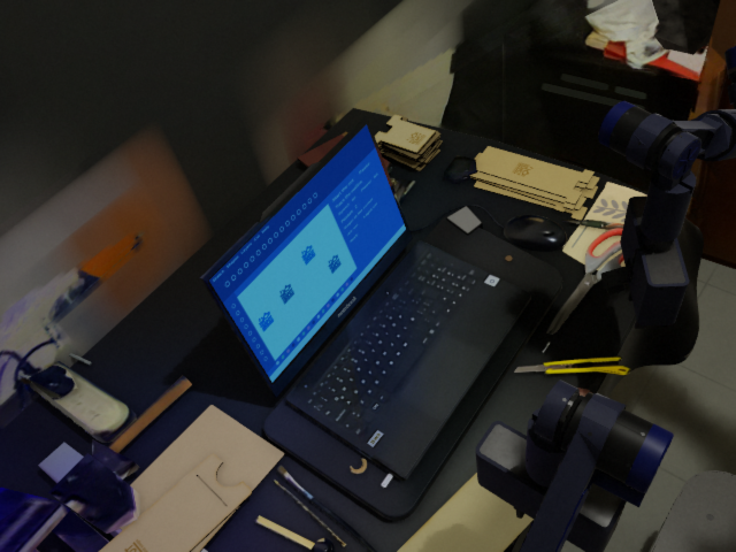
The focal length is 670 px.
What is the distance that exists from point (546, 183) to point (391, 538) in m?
0.701

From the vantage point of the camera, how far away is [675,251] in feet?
2.701

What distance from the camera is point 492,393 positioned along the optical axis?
1017 mm

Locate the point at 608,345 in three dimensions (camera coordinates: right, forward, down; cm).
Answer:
(37.3, 104.2, 10.8)

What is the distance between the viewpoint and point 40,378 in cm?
111.2

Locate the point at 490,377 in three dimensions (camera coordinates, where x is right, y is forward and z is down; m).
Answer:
(0.185, 1.019, 0.154)

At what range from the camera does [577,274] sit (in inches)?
44.71

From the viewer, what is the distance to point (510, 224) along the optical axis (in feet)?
3.914

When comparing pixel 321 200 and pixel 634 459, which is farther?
pixel 321 200

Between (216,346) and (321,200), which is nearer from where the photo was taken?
(321,200)

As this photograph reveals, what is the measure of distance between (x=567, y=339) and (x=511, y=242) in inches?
8.72

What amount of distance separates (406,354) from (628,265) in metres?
0.355

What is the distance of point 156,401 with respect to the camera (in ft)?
3.514

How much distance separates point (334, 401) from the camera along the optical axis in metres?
1.021

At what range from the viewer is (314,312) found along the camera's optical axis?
1.064 meters

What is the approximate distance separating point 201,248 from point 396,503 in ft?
2.124

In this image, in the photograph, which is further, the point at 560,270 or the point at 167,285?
the point at 167,285
